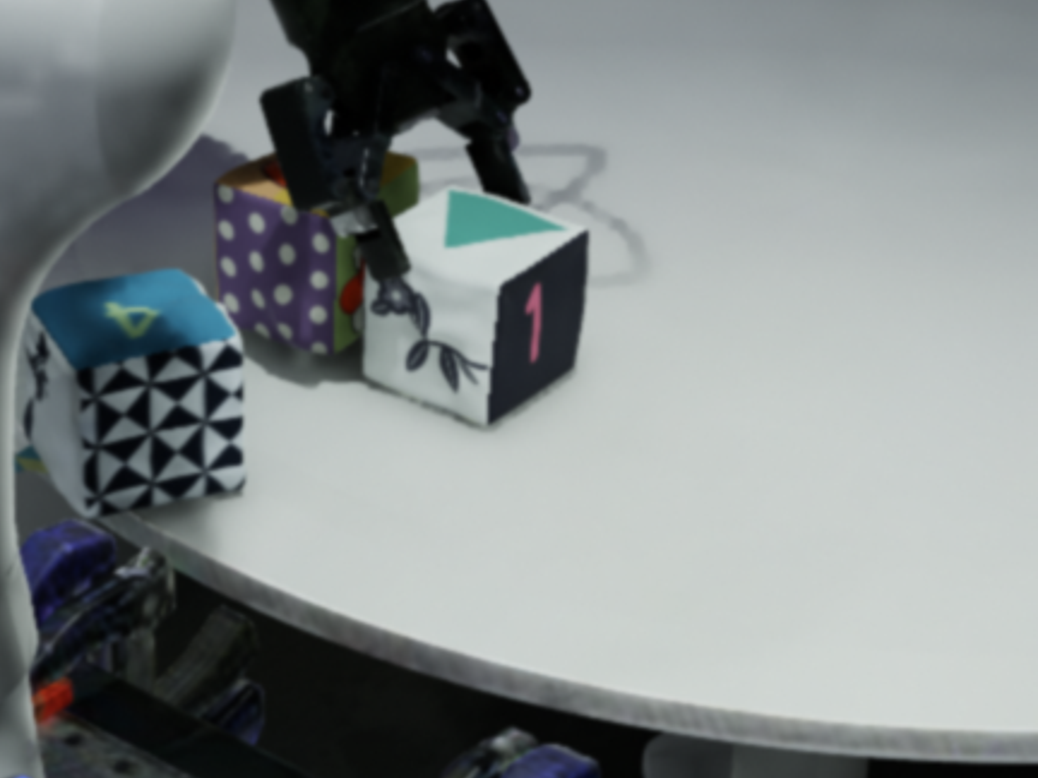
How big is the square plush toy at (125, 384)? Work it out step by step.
Physical span: about 10.8 cm
Endpoints: (121, 276), (131, 508)
Apparent span = sqrt((131 - 121)^2 + (508 - 276)^2) = 232 px
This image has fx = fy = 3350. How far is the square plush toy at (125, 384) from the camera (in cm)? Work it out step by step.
Distance = focal length * physical span / apparent span = 3350 * 10.8 / 232 = 155.9 cm
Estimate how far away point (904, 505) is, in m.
1.508
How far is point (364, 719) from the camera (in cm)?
261.5
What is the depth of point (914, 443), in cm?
155.6
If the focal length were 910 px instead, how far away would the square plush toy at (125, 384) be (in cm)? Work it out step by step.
Distance = focal length * physical span / apparent span = 910 * 10.8 / 232 = 42.4 cm
